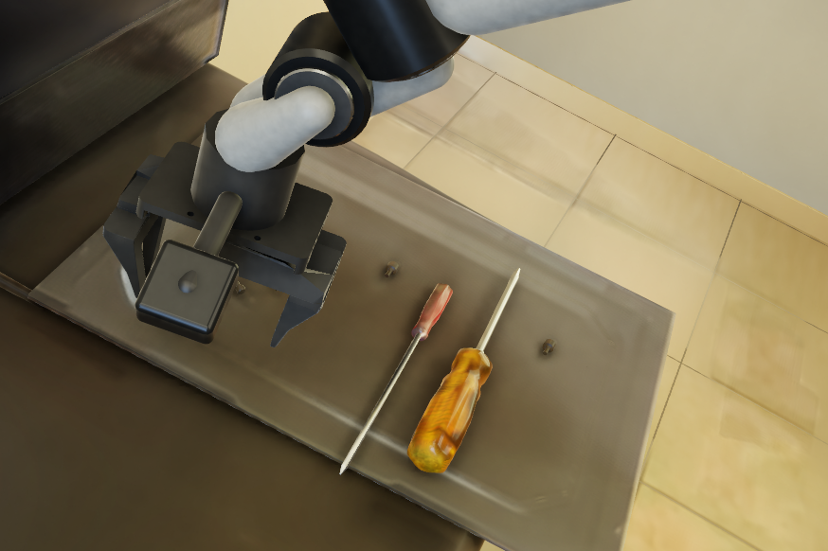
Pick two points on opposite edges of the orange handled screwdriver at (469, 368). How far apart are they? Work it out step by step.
Real size ≈ 2.7 cm
Edge pixels: (453, 360), (487, 377)
Apparent size = √((487 - 453)² + (377 - 360)²) = 38 px
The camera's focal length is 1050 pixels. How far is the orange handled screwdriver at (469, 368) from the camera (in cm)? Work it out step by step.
Distance from the camera = focal length × real size / apparent size = 1050 × 2.7 / 38 = 74.6 cm
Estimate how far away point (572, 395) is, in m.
0.79
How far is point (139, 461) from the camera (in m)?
0.64
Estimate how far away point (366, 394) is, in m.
0.73
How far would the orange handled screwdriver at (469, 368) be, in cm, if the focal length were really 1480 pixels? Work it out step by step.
Distance from the camera = focal length × real size / apparent size = 1480 × 2.7 / 38 = 105.2 cm
